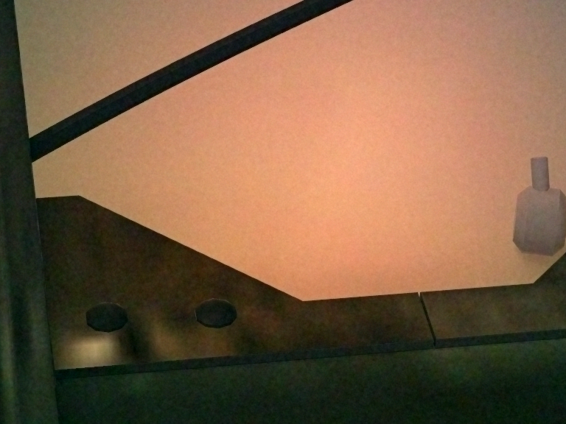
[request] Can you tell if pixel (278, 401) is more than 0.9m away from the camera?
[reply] No.
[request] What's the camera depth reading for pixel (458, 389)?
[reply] 0.393m.
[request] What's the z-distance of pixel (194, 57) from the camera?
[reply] 0.461m.
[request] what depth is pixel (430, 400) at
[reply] 0.390m.
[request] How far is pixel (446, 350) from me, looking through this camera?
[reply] 0.402m.
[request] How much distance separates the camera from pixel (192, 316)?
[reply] 0.404m.
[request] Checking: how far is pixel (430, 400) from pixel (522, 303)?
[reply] 0.033m.
